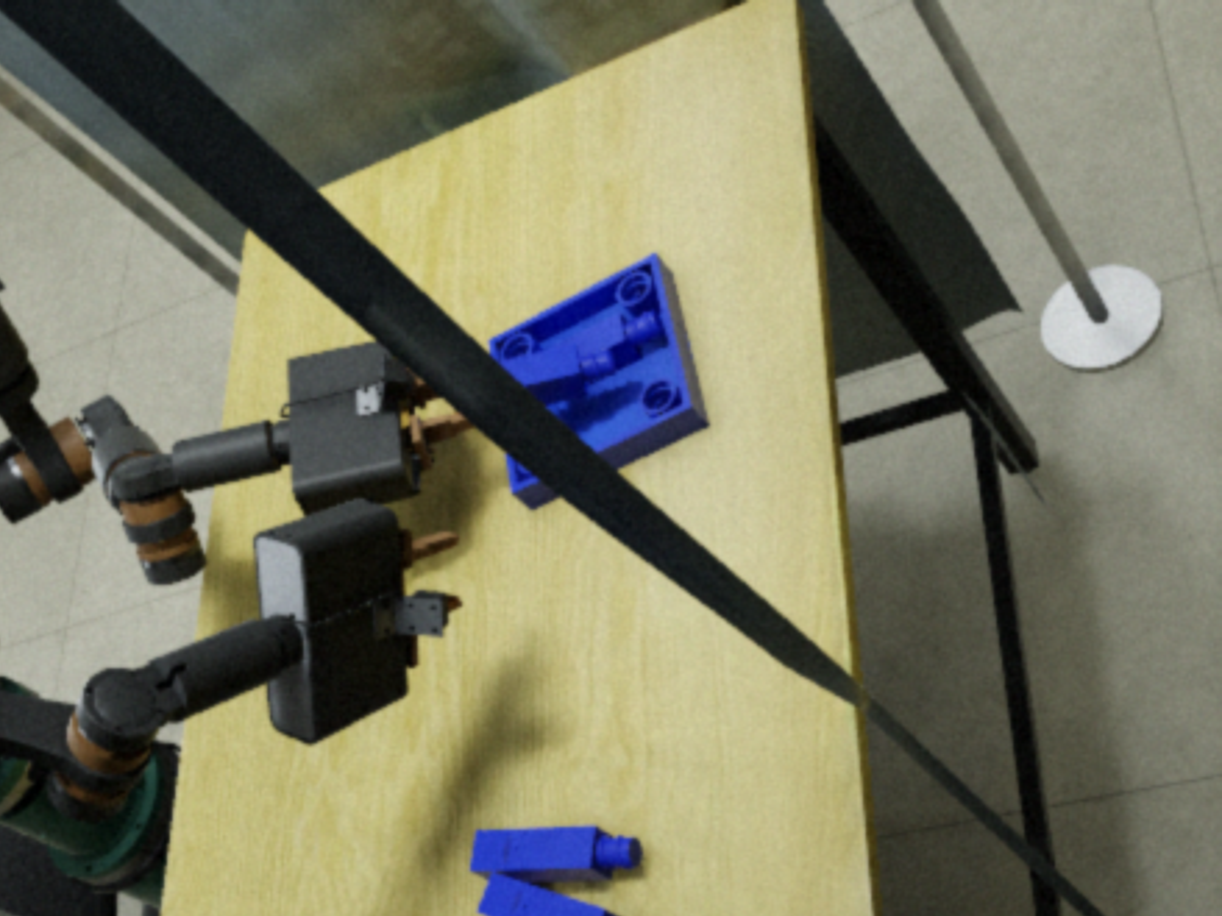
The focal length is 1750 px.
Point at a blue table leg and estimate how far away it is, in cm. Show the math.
Position in the image: (569, 850)
Edges: (556, 827), (556, 882)
Span in pixels = 882 − 827 = 55 px
True span ≈ 3.9 cm
Distance from the camera = focal length × true span / span in pixels = 1750 × 3.9 / 55 = 124.1 cm
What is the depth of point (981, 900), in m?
1.818
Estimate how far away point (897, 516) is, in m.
2.079
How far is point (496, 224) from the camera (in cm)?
155.9
